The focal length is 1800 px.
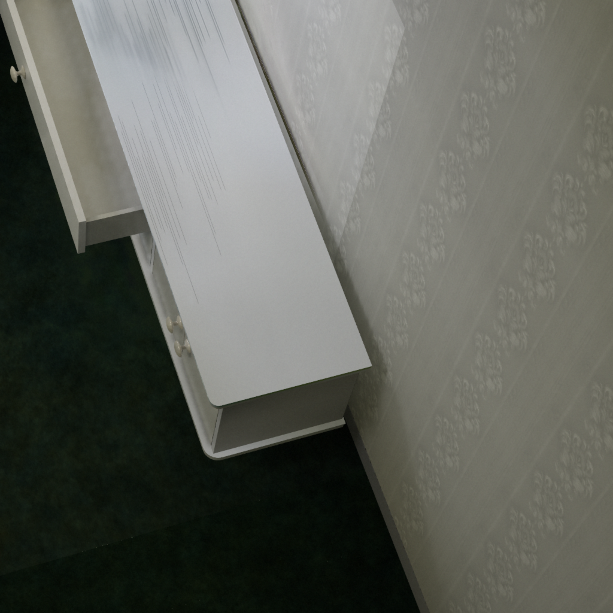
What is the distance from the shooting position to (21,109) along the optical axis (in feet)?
14.036

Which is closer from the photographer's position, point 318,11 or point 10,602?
point 318,11

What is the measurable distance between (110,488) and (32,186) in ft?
2.528

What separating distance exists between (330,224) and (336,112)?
12.09 inches

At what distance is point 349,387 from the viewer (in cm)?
373.3

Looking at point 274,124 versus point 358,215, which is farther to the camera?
point 274,124

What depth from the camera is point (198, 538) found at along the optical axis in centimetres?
385.3

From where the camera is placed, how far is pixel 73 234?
3.820 m

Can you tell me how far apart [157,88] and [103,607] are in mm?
1103

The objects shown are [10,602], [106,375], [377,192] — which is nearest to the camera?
[377,192]

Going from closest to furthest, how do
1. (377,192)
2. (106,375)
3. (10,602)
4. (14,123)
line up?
(377,192) → (10,602) → (106,375) → (14,123)

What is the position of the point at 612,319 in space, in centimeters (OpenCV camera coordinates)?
(43.7, 1.9, 256.6)

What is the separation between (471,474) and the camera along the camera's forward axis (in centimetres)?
331.1

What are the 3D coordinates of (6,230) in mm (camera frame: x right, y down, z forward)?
(-688, -174, 4127)

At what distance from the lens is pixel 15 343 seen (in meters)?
4.003

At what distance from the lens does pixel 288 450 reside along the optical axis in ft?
13.029

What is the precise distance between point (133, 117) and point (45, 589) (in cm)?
101.0

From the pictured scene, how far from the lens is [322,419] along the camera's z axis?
3847mm

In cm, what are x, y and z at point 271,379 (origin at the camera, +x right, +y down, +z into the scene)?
(-6.9, 14.5, 356.1)

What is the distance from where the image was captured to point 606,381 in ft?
8.662

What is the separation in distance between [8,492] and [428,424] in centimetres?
96.2

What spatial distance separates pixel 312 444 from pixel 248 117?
739mm

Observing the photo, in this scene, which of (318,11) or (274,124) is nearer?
(318,11)
